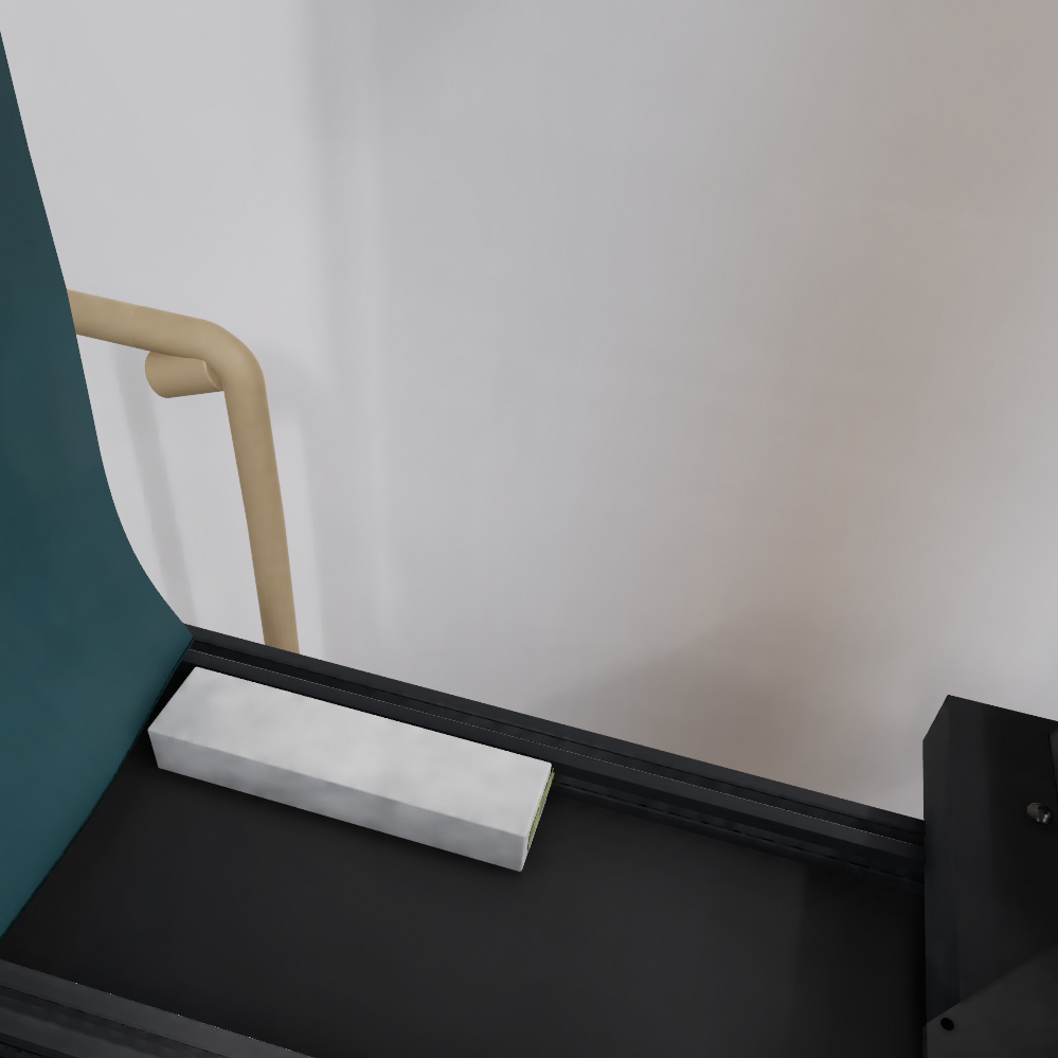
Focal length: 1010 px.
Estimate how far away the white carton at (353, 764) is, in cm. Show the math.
True size ≈ 14.6 cm
Opposite edges: (161, 710), (540, 818)
Size in pixels = √((540 - 161)² + (818 - 710)²) = 394 px
Distance from the camera = focal length · true size / size in pixels = 1010 · 14.6 / 394 = 37.4 cm
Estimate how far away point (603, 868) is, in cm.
36.9
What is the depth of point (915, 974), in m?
0.349
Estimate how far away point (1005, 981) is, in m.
0.299
